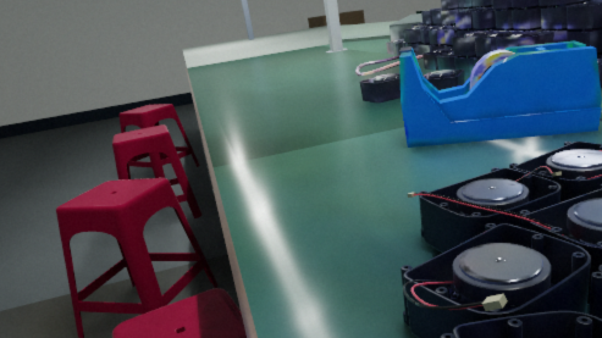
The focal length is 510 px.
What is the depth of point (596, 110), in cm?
53.0
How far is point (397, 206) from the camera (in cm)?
42.4
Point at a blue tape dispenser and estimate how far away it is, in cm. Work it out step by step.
Location: (530, 107)
Endpoints: (400, 97), (599, 80)
Size in the image = sqrt((599 - 400)**2 + (97 - 80)**2) = 200 px
Real size ~ 20.4 cm
Distance from the camera = focal length * real size / size in the image = 510 * 20.4 / 200 = 52.0 cm
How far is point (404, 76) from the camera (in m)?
0.548
